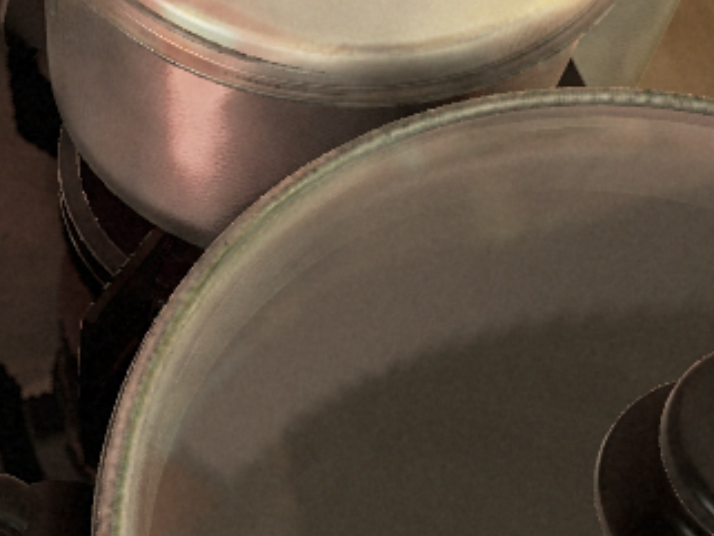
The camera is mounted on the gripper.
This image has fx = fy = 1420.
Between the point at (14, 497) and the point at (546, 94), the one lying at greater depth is the point at (546, 94).
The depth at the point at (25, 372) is 462 mm.
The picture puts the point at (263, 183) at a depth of 390 mm.
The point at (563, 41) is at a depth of 367 mm.
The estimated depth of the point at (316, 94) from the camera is 351 mm.
